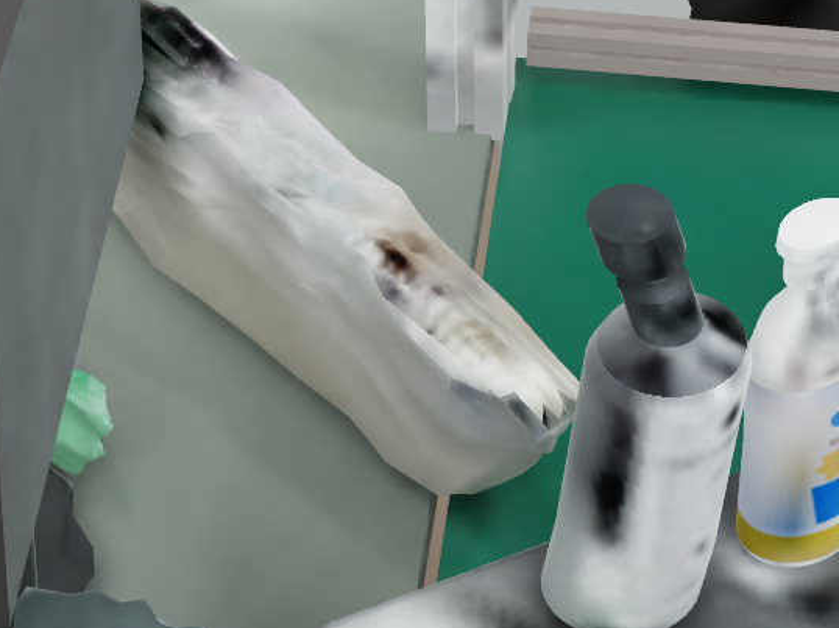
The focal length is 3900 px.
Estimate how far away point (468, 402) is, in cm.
188.9
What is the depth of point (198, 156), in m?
1.99
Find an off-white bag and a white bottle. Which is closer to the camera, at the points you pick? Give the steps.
Off-white bag: at (322, 231), depth ≈ 193.1 cm
White bottle: at (651, 423), depth ≈ 162.5 cm
Comparison: 162.5 < 193.1
Closer: white bottle
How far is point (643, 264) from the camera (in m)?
1.61
